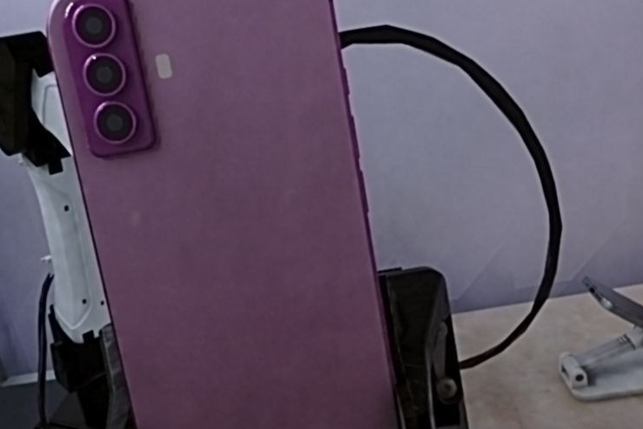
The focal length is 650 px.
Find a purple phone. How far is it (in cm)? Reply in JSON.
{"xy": [273, 345], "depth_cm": 17.1}
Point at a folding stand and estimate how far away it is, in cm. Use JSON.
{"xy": [588, 376], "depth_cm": 66.7}
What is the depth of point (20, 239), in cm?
87.3
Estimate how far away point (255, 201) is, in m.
0.166
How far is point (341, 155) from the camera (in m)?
0.164
